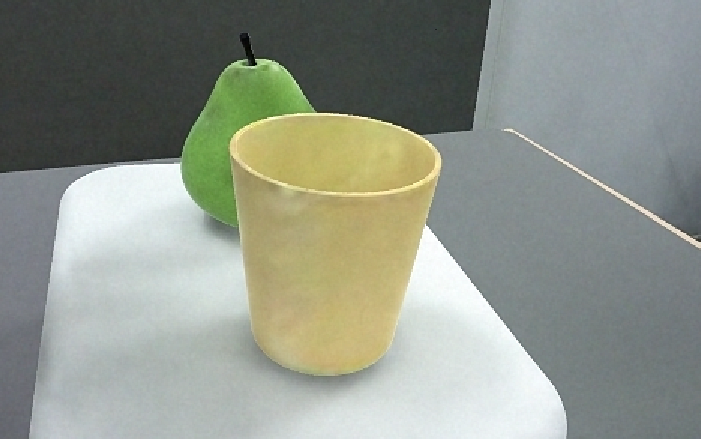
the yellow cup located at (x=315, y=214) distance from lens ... 0.236 meters
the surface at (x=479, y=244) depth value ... 0.581 meters
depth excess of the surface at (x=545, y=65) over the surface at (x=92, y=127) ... 0.937 meters
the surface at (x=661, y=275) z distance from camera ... 0.559 meters
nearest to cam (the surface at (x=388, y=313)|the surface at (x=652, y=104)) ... The surface at (x=388, y=313)
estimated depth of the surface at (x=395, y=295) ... 0.268 meters
